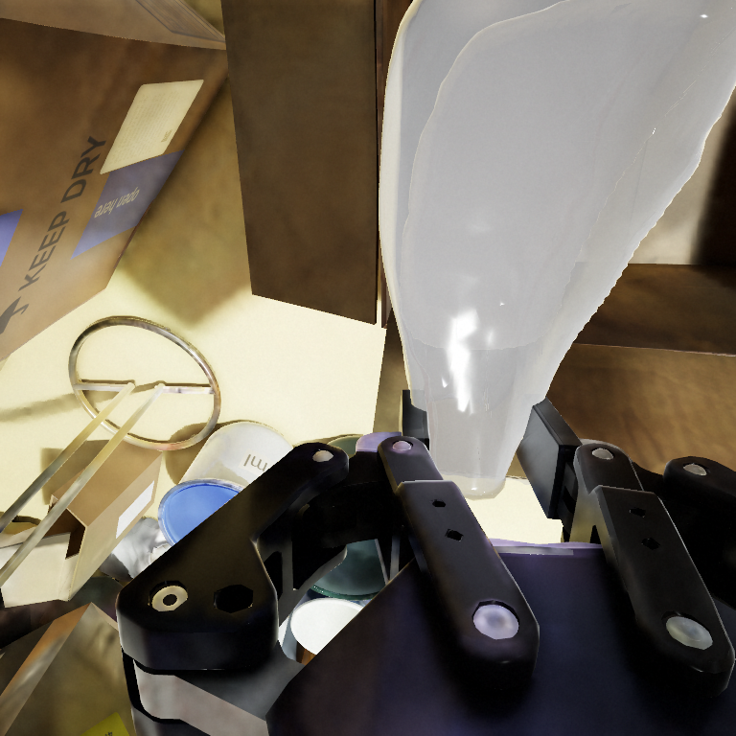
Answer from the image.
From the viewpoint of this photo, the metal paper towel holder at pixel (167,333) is 426 mm away.
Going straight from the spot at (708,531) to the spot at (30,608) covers 594 mm.
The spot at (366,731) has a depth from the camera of 63 mm.
